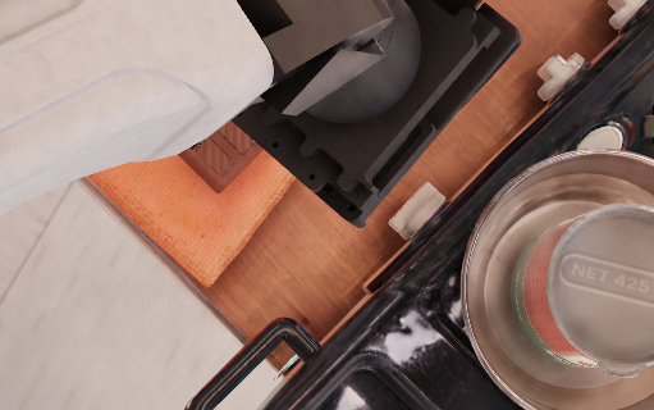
In the comparison between the surface at 55,295 and the surface at 652,276, the closer to the camera is the surface at 652,276.
From the viewpoint of this photo, the surface at 65,263 is 5.2 feet away.
Seen from the camera, the surface at 618,62 lies at a depth of 2.8 feet.
The image puts the surface at 67,310 at a depth of 5.1 feet.
In this image, the depth of the surface at 311,332 is roughly 2.8 feet.
The camera is separated from the surface at 36,390 by 5.1 feet.
The real-world distance between the surface at 67,310 and the surface at 652,276 is approximately 2.9 feet.
